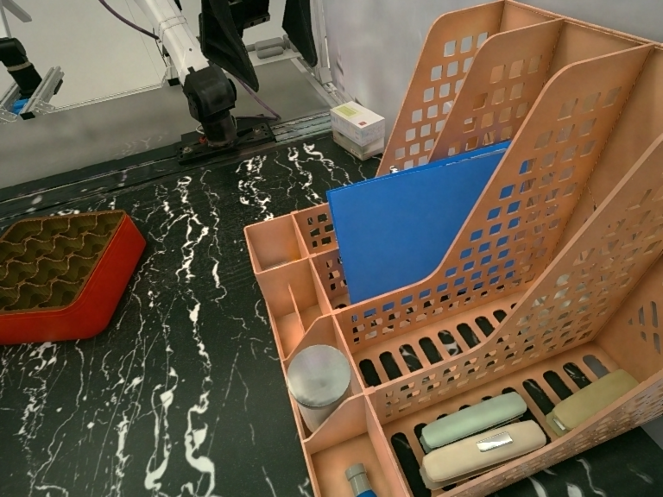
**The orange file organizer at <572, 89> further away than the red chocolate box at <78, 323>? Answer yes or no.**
No

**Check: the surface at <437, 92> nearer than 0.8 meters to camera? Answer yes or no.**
Yes

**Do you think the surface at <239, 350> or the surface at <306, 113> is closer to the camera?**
The surface at <239, 350>

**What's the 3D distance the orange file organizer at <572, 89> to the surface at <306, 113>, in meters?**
0.669 meters

